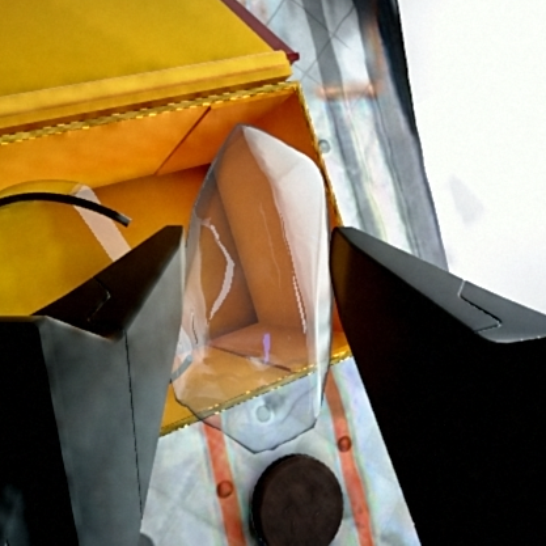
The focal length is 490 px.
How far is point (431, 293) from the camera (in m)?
0.07
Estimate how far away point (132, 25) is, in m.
0.17
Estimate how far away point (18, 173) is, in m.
0.17
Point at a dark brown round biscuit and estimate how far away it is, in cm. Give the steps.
Pixel: (301, 498)
Edges: (251, 499), (344, 499)
Size in pixels = 344 - 251 = 93 px
Actual size ≈ 4.7 cm
Depth = focal length · actual size / size in pixels = 490 · 4.7 / 93 = 24.8 cm
